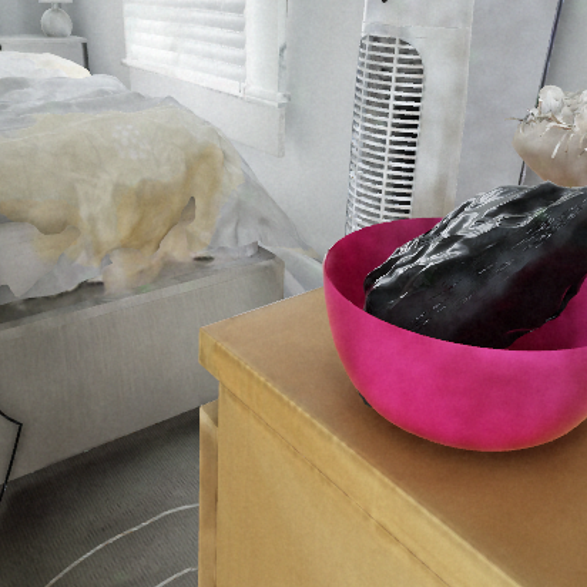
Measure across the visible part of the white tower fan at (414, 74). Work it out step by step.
True size ≈ 13.4 cm
Edges: (356, 70), (467, 79)
Size in pixels = √((467 - 356)² + (79 - 70)²) = 111 px
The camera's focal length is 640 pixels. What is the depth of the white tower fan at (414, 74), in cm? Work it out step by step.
Distance = focal length · true size / size in pixels = 640 · 13.4 / 111 = 77.3 cm
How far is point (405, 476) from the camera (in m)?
0.218
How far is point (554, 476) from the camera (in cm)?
21.9
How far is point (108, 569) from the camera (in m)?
1.070
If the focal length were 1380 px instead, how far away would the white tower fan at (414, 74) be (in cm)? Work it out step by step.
Distance = focal length · true size / size in pixels = 1380 · 13.4 / 111 = 166.6 cm
